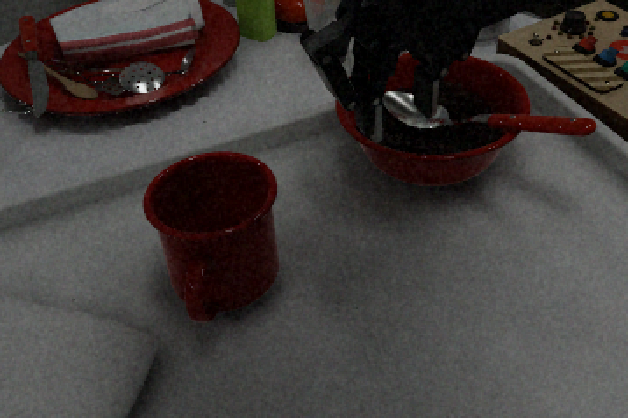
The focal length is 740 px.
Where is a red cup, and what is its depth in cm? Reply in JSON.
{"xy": [209, 236], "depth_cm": 46.9}
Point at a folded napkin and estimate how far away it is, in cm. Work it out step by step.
Pixel: (99, 27)
Opposite edges: (61, 48), (199, 5)
Size in the image = √((199 − 61)² + (48 − 5)²) = 145 px
Physical size ≈ 16.2 cm
Distance = focal length × physical size ÷ size in the image = 740 × 16.2 ÷ 145 = 82.7 cm
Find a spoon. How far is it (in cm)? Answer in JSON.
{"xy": [555, 125], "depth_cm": 55.3}
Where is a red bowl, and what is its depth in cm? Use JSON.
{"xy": [476, 158], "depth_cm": 57.8}
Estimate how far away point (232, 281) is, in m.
0.50
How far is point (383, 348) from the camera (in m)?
0.49
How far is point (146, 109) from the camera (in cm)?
74.4
